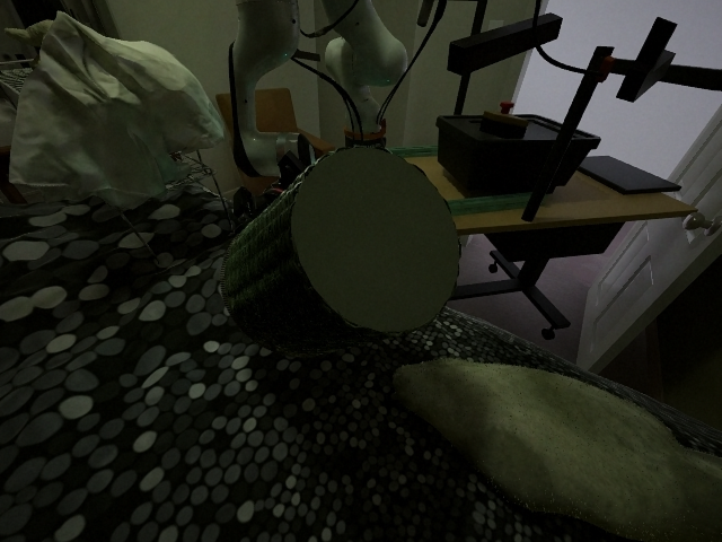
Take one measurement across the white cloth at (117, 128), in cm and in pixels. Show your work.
Actual size ≈ 32.5 cm
Opposite edges: (94, 195), (148, 41)
Size in the image = √((148 − 94)² + (195 − 41)²) = 163 px
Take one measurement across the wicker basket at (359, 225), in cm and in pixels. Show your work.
Actual size ≈ 18.0 cm
Opposite edges: (279, 195), (411, 332)
Size in the image = √((411 − 279)² + (332 − 195)²) = 190 px
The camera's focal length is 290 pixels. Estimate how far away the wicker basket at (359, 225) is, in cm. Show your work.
Depth = focal length × actual size ÷ size in the image = 290 × 18.0 ÷ 190 = 27.5 cm
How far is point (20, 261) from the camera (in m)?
0.677
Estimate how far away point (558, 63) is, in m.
0.384
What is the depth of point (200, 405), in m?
0.457
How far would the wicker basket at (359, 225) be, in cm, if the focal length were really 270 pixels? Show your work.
Depth = focal length × actual size ÷ size in the image = 270 × 18.0 ÷ 190 = 25.6 cm
